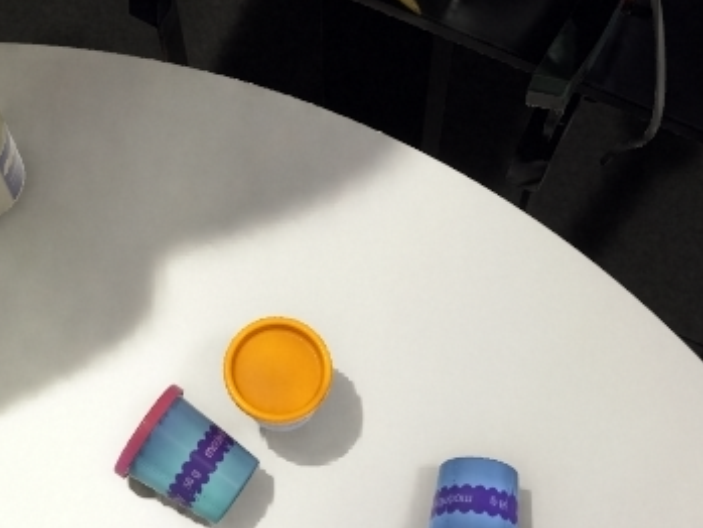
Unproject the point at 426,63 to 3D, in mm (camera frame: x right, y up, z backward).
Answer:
(48, 130, -1144)

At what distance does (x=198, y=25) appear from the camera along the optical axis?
1711 millimetres

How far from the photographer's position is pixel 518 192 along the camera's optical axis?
5.459 ft

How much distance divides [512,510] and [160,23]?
347 mm

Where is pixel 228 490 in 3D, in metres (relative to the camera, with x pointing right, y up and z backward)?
(-0.057, -0.105, -0.813)

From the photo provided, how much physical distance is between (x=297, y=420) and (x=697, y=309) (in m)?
0.90

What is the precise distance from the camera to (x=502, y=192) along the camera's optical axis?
1664 mm

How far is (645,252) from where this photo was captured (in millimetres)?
1648

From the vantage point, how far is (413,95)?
120.2 centimetres

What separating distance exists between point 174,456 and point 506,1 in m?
0.29

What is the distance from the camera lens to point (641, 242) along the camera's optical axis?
165.0cm

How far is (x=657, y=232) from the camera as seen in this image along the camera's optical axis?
165.3 cm

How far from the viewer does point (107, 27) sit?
1.71 metres
